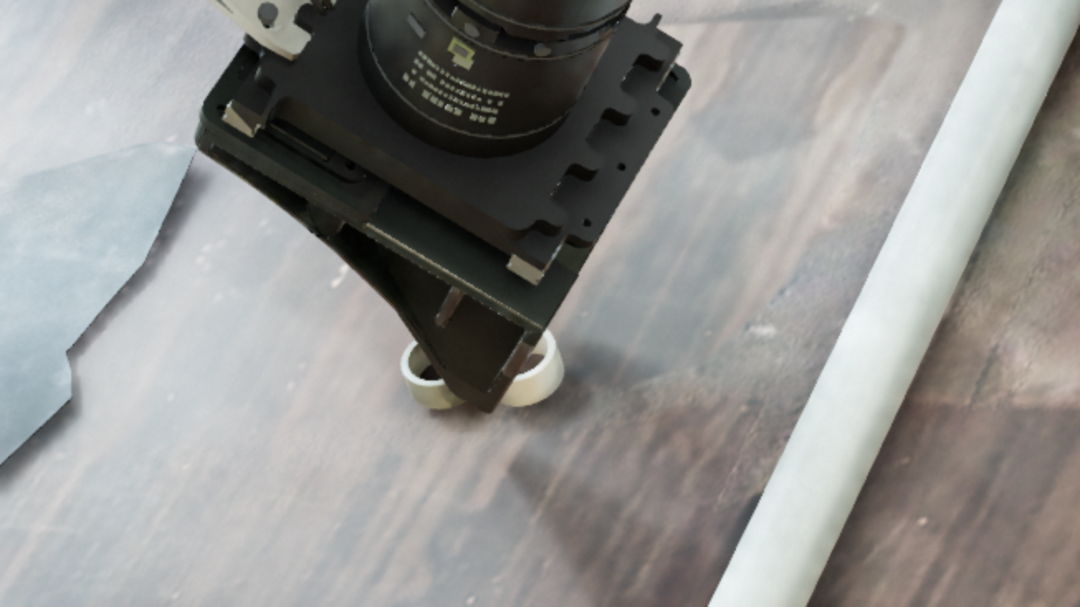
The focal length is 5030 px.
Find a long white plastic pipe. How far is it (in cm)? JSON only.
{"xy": [827, 475], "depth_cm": 125.8}
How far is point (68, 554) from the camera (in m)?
1.327
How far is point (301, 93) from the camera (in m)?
1.226
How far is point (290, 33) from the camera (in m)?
1.237
